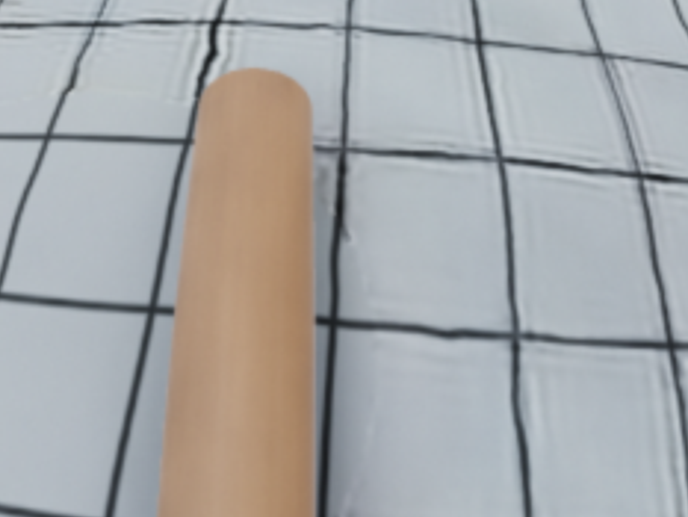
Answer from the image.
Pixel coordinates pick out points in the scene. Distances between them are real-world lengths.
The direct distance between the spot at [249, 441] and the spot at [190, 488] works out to 12 mm.
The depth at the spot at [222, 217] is 129 mm.
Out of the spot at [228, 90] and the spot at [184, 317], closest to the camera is the spot at [184, 317].
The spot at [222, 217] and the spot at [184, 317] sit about 20 mm from each other.
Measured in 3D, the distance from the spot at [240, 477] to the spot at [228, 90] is 82 mm.
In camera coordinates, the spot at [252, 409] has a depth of 109 mm.
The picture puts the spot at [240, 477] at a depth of 103 mm.
